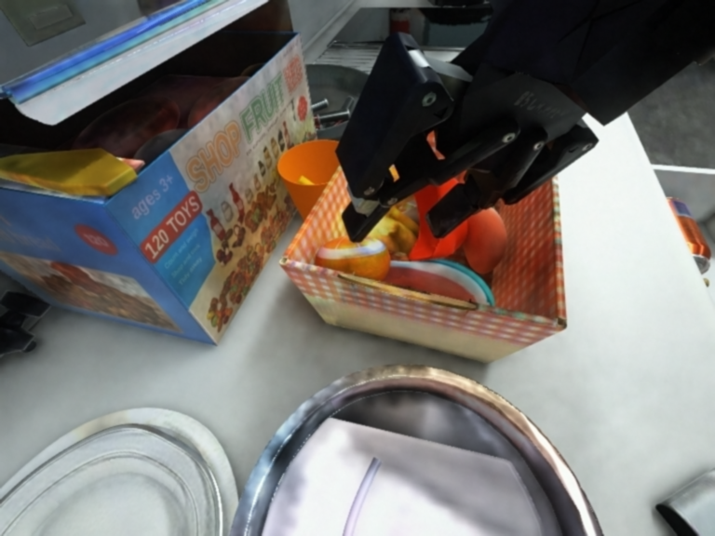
- Quick one: depth of the reddish oval toy located at <490, 236>?
A: 17.5 cm B: 29.2 cm C: 10.5 cm D: 6.3 cm
- B: 29.2 cm
- Quick one: depth of the yellow toy block located at <42, 169>?
A: 34.1 cm B: 108.3 cm C: 60.7 cm D: 19.1 cm
- D: 19.1 cm
- Quick one: depth of the spot at <196, 374>?
A: 28.2 cm B: 40.8 cm C: 19.5 cm
- A: 28.2 cm
- Quick one: depth of the spot at <413, 99>?
A: 18.3 cm B: 11.2 cm C: 6.8 cm D: 30.2 cm
- B: 11.2 cm
- Quick one: depth of the spot at <442, 226>?
A: 23.6 cm B: 40.6 cm
- A: 23.6 cm
- Quick one: depth of the spot at <605, 173>?
A: 90.9 cm B: 19.1 cm C: 41.7 cm
- C: 41.7 cm
